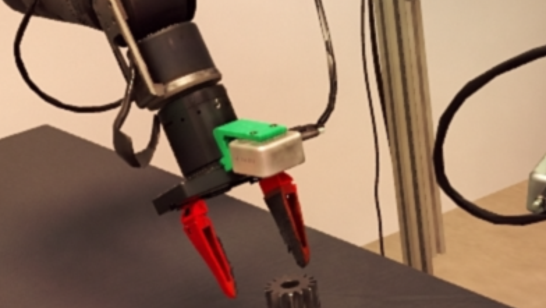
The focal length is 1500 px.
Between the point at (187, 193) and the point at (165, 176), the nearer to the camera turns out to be the point at (187, 193).
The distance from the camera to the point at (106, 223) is 1.62 m.
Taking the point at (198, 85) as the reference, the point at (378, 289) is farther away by 0.20 m.
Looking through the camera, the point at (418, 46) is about 2.32 m away.
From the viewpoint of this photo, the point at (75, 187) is 1.76 m away.
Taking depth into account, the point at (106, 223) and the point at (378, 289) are 0.39 m apart.
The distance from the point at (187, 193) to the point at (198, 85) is 0.09 m.
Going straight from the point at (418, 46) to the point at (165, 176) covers 0.70 m.
